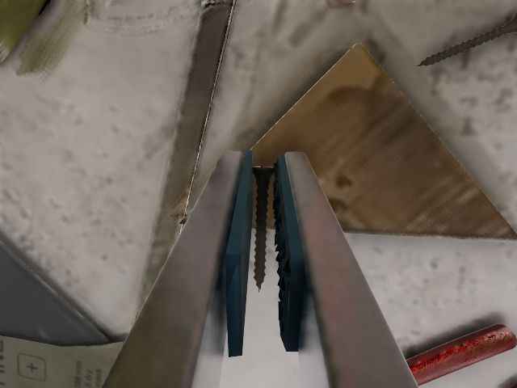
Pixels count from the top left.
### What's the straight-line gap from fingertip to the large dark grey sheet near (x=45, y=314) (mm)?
145 mm, roughly.

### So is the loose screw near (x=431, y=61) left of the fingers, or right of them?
Easy: right.

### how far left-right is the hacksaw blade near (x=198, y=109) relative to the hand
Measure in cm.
From here, 3 cm left.

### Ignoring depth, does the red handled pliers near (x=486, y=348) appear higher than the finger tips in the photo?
No.

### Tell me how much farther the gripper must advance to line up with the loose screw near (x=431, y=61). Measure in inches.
Looks like 2 in.

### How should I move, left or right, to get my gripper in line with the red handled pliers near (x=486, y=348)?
Going by the photo, right.

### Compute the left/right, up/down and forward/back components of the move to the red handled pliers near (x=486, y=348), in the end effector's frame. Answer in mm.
You'd move 101 mm right, 85 mm down and 15 mm forward.

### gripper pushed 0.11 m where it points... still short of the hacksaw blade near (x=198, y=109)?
No.

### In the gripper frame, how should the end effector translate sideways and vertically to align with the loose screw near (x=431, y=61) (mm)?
Go 65 mm right and 33 mm up.

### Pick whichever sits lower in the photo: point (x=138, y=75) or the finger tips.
In the photo, the finger tips appear lower than point (x=138, y=75).

